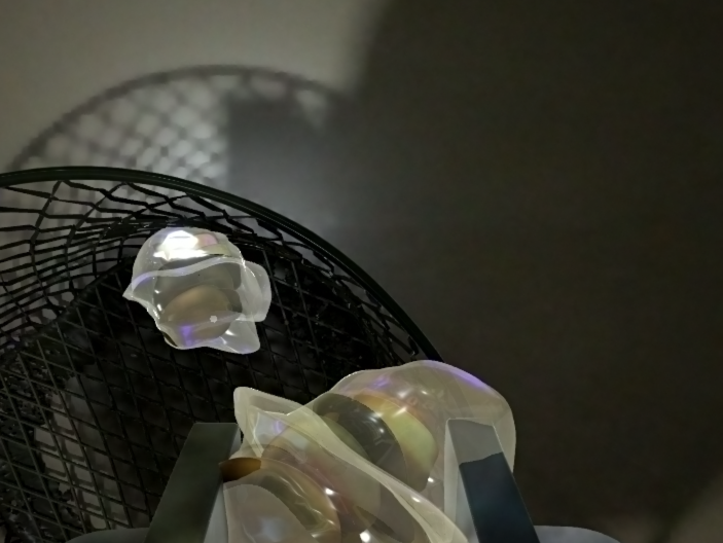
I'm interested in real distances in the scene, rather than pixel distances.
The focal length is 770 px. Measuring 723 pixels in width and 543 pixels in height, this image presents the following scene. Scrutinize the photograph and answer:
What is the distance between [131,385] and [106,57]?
11.3 cm

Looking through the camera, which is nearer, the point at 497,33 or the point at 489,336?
the point at 497,33

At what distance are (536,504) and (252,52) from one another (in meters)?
0.194

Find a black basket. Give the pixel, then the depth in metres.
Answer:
(113, 314), 0.268 metres

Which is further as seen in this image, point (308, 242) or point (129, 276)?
point (129, 276)

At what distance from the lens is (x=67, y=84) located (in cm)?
25.5

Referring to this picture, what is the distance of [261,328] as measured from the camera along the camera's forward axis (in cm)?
27.1

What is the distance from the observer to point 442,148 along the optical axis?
26.2 cm

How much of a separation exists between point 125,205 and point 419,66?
11.0 centimetres

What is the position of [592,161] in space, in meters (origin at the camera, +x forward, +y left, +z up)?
(0.264, -0.079, 0.037)

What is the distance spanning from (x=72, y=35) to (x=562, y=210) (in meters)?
0.174

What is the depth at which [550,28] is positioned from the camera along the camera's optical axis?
254 mm

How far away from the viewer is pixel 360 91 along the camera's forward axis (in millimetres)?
257

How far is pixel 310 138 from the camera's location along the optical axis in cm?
26.0

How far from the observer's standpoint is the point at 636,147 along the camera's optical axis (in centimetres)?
26.3

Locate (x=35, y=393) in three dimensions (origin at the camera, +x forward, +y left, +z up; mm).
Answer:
(274, 116, -43)

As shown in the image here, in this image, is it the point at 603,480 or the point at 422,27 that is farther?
the point at 603,480

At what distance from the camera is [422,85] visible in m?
0.257
